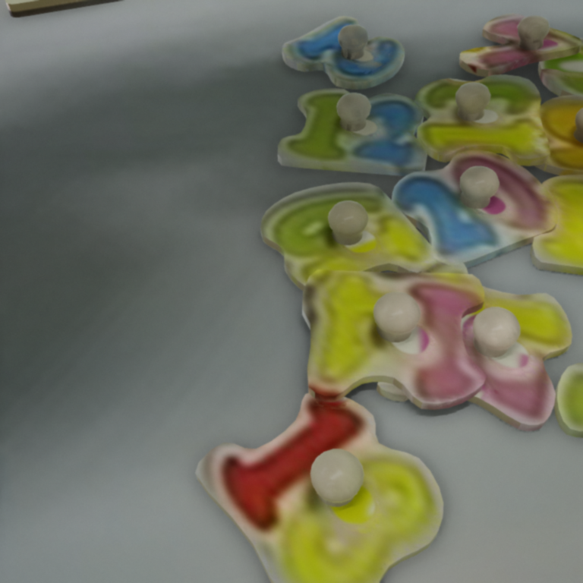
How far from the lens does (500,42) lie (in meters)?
0.268

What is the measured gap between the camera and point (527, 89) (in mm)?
241

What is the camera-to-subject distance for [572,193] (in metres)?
0.210

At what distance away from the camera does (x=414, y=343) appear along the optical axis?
0.565 ft

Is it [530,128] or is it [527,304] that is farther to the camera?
[530,128]

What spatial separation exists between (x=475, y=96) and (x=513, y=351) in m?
0.096

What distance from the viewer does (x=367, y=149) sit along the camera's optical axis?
227mm

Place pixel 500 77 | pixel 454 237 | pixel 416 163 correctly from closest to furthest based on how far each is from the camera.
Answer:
pixel 454 237
pixel 416 163
pixel 500 77

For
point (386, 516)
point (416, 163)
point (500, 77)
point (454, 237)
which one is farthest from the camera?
point (500, 77)

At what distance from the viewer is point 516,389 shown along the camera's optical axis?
0.167 m

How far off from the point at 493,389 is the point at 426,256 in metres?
0.046

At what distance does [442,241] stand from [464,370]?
0.047 metres

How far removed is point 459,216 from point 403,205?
0.057ft

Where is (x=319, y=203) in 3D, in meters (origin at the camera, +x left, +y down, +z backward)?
(-0.009, -0.027, -0.210)

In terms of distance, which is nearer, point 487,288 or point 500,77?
point 487,288

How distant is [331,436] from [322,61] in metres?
0.158

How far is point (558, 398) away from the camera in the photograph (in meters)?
0.166

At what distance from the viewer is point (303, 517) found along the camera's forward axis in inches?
5.84

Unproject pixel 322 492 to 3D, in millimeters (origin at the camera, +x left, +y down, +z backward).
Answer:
(-7, 43, -144)

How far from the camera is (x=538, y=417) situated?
162 mm

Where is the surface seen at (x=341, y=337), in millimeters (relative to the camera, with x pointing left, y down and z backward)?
(-13, 12, -174)

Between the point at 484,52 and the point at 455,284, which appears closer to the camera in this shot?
the point at 455,284

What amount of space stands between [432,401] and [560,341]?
0.041 m
